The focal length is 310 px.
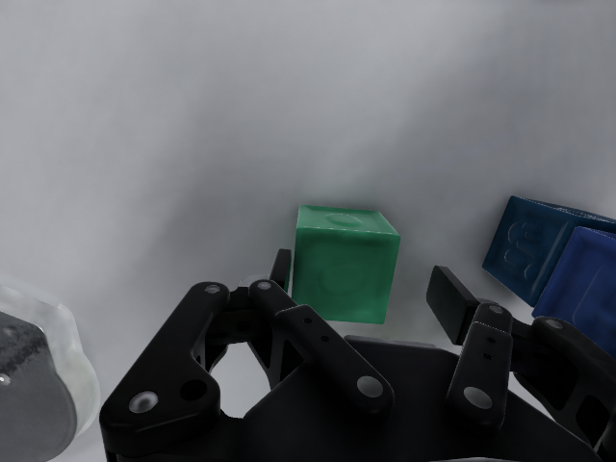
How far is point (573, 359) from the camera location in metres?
0.10

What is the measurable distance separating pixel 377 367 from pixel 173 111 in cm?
18.1

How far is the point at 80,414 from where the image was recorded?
9.59 inches

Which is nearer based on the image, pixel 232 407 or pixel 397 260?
pixel 397 260

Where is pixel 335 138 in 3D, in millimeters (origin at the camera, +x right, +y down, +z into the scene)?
(17, -58, 191)

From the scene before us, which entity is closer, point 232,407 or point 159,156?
point 159,156

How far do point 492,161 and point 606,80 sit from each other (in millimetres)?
75

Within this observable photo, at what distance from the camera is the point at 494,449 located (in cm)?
6.7

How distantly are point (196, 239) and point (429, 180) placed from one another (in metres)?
0.16

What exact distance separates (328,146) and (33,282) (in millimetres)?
236

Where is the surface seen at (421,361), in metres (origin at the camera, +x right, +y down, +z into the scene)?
(0.033, 0.038, 0.090)

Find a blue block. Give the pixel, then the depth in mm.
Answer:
[525, 262], 182 mm

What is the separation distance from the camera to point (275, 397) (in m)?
0.07

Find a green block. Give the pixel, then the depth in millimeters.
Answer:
(362,275), 163 millimeters

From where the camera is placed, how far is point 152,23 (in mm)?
171

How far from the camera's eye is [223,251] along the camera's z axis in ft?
0.71

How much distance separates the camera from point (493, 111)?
0.610 ft

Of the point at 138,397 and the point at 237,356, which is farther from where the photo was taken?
the point at 237,356

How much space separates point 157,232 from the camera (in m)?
0.21
